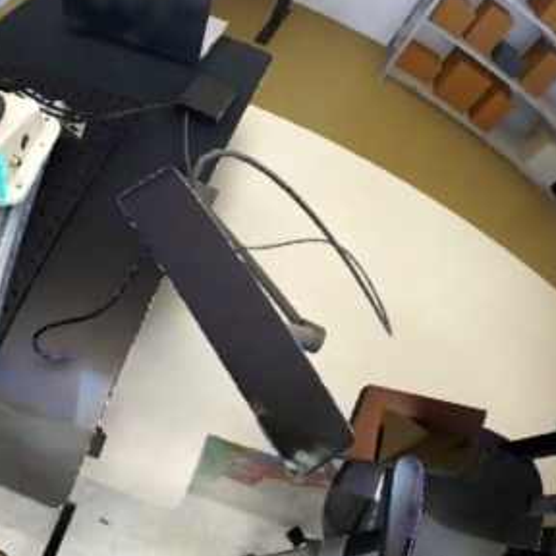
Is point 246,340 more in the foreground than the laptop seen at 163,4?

Yes

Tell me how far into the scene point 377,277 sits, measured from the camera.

Around 174.6 cm

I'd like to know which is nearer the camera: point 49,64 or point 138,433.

Point 49,64

